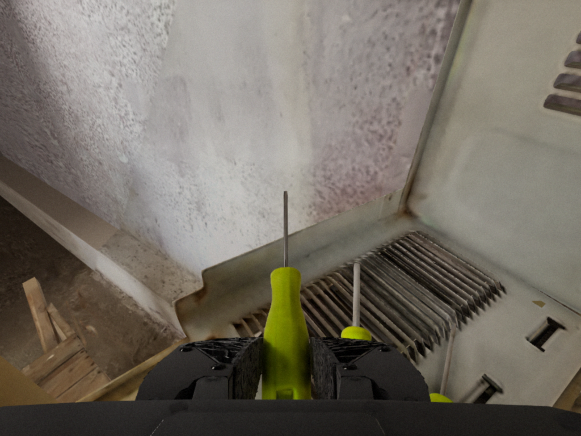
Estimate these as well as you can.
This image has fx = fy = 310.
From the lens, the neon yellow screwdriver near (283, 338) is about 5.8 in away.
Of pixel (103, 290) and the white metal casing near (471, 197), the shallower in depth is the white metal casing near (471, 197).
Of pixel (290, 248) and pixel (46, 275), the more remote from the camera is pixel (46, 275).
